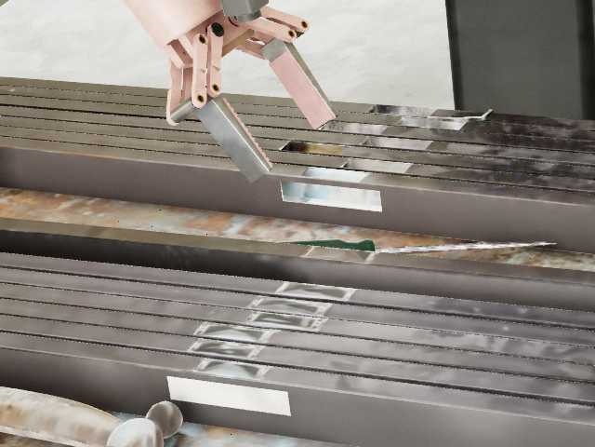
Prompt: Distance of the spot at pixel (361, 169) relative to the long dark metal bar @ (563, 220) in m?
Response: 0.17 m.

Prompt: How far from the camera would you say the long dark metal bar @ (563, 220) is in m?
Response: 1.28 m.

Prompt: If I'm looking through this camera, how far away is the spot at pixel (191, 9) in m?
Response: 1.24 m.

